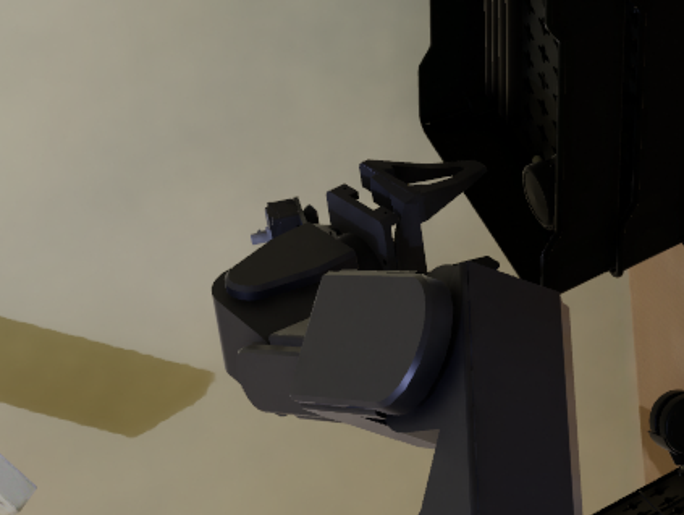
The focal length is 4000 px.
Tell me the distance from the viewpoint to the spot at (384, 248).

It's roughly 8.4 ft from the lens.

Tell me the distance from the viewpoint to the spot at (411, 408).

It's roughly 7.4 ft from the lens.

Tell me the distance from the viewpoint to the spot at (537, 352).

It's roughly 7.4 ft from the lens.

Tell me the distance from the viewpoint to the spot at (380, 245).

It's roughly 8.4 ft from the lens.

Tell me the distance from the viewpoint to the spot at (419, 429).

It's roughly 7.4 ft from the lens.

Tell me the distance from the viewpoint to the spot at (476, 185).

It's roughly 9.0 ft from the lens.

